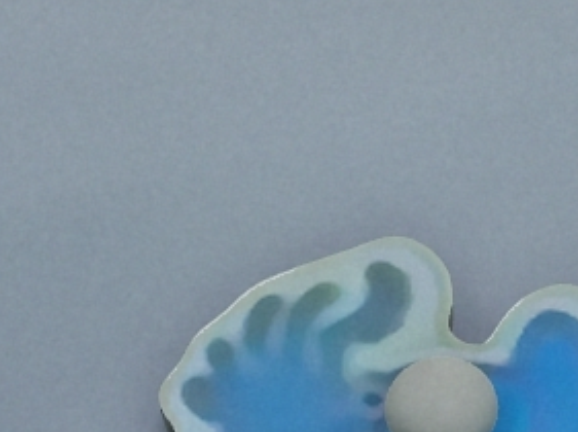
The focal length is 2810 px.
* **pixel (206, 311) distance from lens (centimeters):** 34.0
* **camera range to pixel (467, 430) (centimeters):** 31.0
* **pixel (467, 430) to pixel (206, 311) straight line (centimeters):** 4.4
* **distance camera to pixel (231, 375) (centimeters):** 32.9
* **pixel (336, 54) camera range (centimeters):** 36.3
